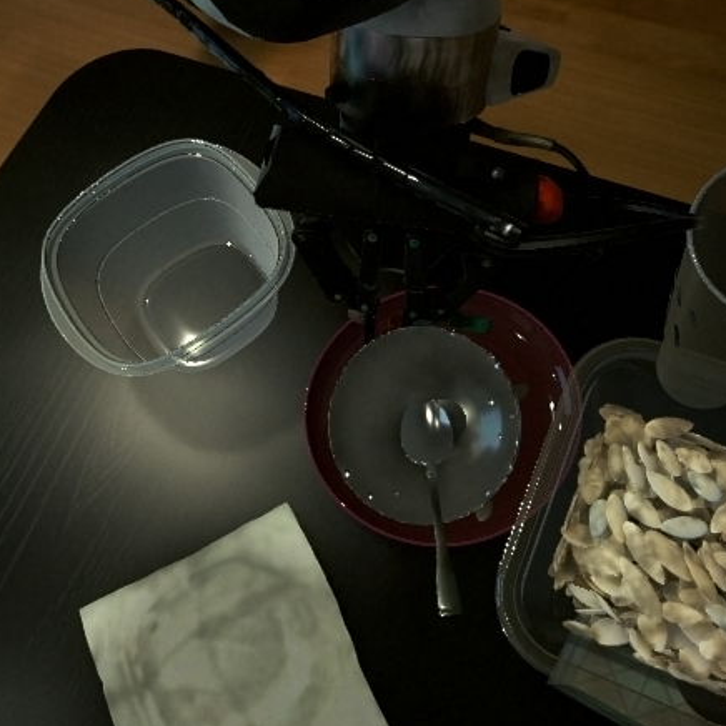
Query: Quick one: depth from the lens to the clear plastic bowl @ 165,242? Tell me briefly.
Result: Depth: 59.8 centimetres.
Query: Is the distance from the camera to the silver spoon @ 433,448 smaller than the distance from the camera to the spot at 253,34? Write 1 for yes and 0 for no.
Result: 0
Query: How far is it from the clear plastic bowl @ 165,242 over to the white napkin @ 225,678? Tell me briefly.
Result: Approximately 32.7 centimetres.
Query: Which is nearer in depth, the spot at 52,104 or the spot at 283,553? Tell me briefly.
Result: The spot at 283,553.
